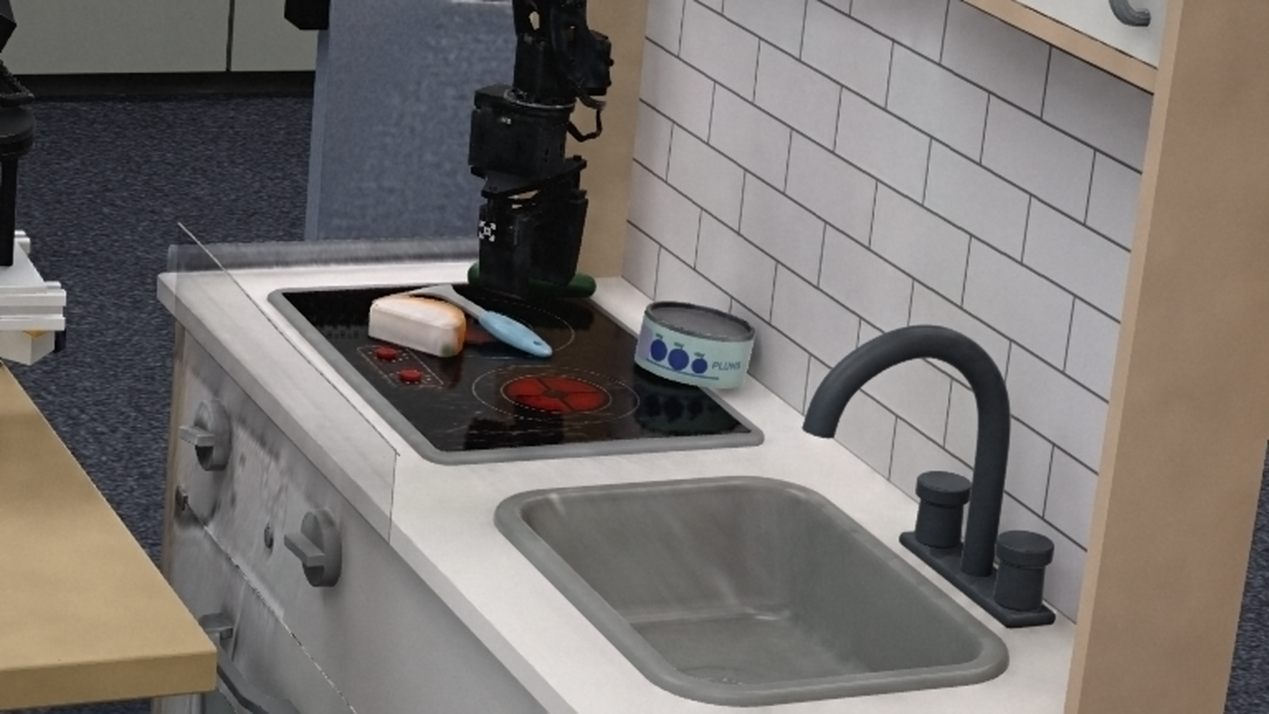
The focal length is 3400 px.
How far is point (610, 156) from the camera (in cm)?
206.2
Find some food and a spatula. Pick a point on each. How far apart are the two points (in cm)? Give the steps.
Food: at (433, 326), depth ≈ 189.7 cm
Spatula: at (443, 291), depth ≈ 196.3 cm
Gap in the image plane ≈ 2.1 cm
Depth gap = 196.3 - 189.7 = 6.6 cm
Straight-line distance = √(gap in the image plane² + depth gap²) = √(2.1² + 6.6²) = 6.9 cm
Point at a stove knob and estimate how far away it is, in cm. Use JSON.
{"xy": [324, 569], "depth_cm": 177.2}
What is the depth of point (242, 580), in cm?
192.8
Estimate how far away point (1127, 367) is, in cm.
144.0
